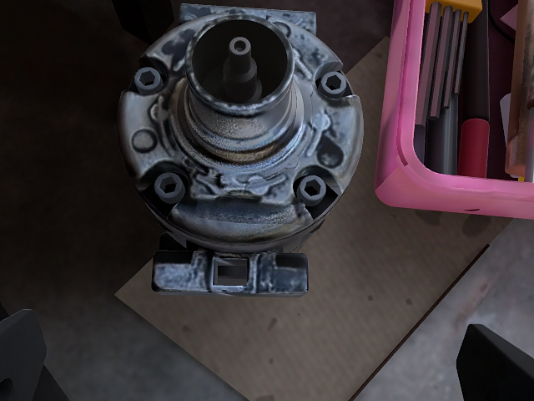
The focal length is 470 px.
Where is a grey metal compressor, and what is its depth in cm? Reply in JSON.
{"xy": [252, 110], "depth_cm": 17.0}
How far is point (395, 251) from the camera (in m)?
0.388
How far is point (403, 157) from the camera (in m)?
0.289
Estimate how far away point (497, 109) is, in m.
0.421
